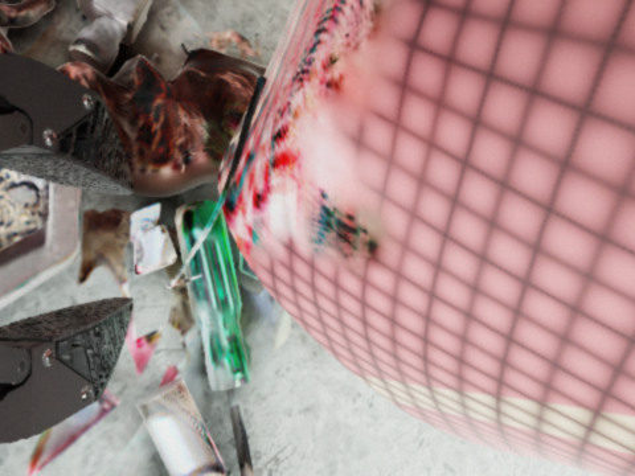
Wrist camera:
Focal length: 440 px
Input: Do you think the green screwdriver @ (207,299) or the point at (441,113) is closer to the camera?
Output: the point at (441,113)
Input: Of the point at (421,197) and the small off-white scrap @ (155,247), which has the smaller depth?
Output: the point at (421,197)
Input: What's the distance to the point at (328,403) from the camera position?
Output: 0.269 m
